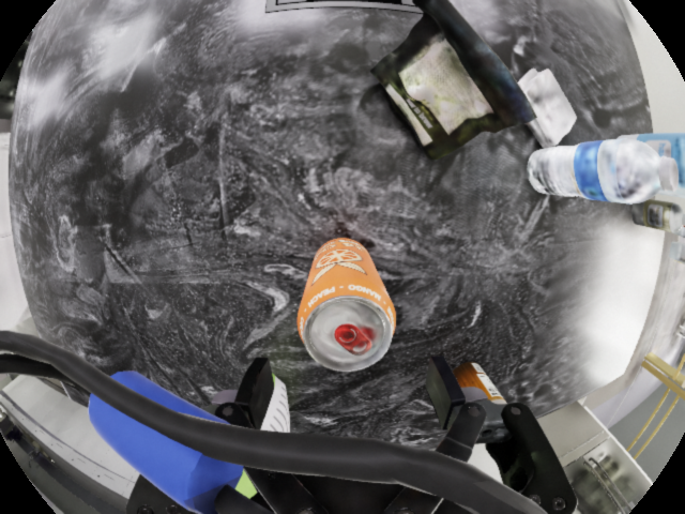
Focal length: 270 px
Distance of the small pump bottle located at (637, 216) relative to the orange can located at (346, 312)? Use m. A rough figure will do. Just the number. -> 0.60
Estimate depth: point (382, 74). Use m. A rough figure will do. Just the number. -> 0.22
By what amount is the small pump bottle located at (637, 216) deeper than the orange can located at (346, 312)? Use m. A rough figure will do. Just the number. -> 0.13
Please report the distance between the lens and point (453, 71). Use m. A rough figure will do. Just the number. -> 0.17
I need the actual distance from the small water bottle located at (596, 179) to point (444, 85), not the on-screen one. Use m. A rough figure will do. Just the number. -> 0.18
How far is point (453, 71) located from point (382, 74)? Use m. A rough figure will do. Just the number. -> 0.08
If I'm looking through this camera, how far away is the small water bottle located at (596, 179)? Use m. A rough figure will do. Just the number. -> 0.16
Is point (549, 185) farther from the camera than point (271, 384)? -> Yes.
